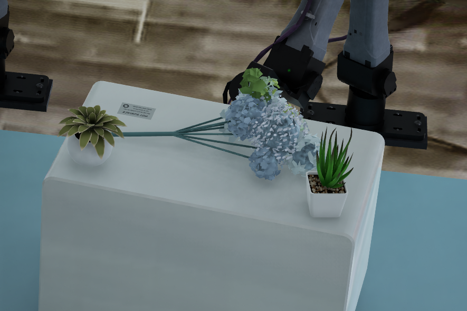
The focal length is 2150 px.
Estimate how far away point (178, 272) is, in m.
2.93
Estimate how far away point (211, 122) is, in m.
3.02
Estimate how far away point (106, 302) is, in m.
2.98
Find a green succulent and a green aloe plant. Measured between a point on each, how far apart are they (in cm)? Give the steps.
Green succulent: pixel (93, 134), depth: about 286.3 cm
Green aloe plant: pixel (325, 201), depth: about 283.9 cm
Difference across the image: about 32.0 cm
Depth difference = 286.3 - 283.9 = 2.4 cm
Distance = sqrt(difference across the image^2 + depth difference^2) = sqrt(32.0^2 + 2.4^2) = 32.1 cm
